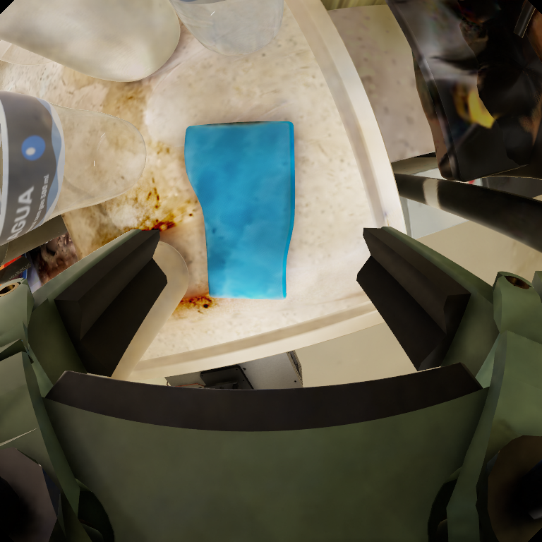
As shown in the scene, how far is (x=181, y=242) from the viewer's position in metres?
0.21

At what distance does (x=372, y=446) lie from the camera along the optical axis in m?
0.02

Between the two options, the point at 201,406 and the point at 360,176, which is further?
the point at 360,176

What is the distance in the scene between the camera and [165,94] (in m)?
0.16

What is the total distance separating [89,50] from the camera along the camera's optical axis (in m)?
0.08

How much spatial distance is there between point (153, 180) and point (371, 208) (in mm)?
176

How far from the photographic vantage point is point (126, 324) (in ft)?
0.20

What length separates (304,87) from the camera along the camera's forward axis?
0.15m

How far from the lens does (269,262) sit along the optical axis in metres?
0.18

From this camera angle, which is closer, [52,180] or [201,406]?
[201,406]

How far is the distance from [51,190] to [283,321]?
0.20 metres

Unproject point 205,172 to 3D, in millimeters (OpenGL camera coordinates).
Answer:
(-44, 65, -158)

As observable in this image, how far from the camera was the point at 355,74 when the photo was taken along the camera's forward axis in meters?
0.14

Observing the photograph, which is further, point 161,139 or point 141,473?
point 161,139

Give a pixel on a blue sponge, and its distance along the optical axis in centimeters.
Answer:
[250,211], 16.8 centimeters

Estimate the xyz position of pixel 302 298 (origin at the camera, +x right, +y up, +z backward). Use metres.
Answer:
(0.027, -0.023, -0.220)

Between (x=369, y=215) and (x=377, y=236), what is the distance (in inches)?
4.87

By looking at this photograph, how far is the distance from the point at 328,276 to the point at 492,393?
0.642 ft
